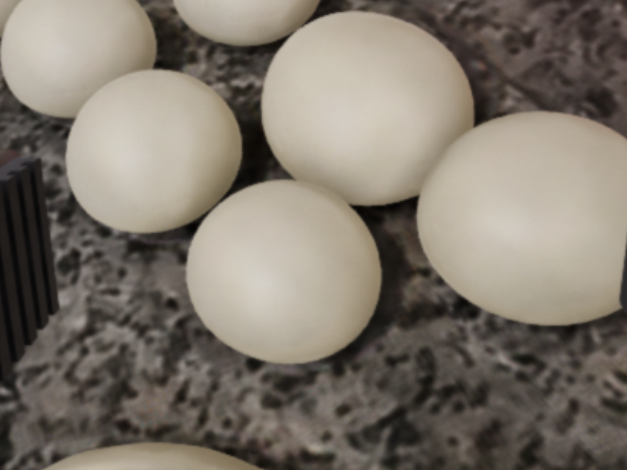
Is the dough ball at x=545, y=228 nearer the camera than point x=621, y=52, or is it the reverse? Reply in plain English.
Answer: Pretty sure it's the dough ball at x=545, y=228.
Estimate, in the real 3D scene, the distance from point x=152, y=327 to the dough ball at x=545, y=228. Reply in plain English.
Answer: Somewhere around 0.113 meters.
What is the distance between the camera and point x=477, y=187? Reply in plain English.
Answer: Maybe 0.208 meters.
Where along the depth axis is point x=152, y=327, counting from the camera? Reply in plain English.
Answer: Looks like 0.233 meters.
How much is the distance from point x=352, y=412 to point x=621, y=52? Reply in plain English.
Answer: ~0.159 meters
Less than 0.3 meters between the lens and point x=35, y=374?
Answer: Yes.
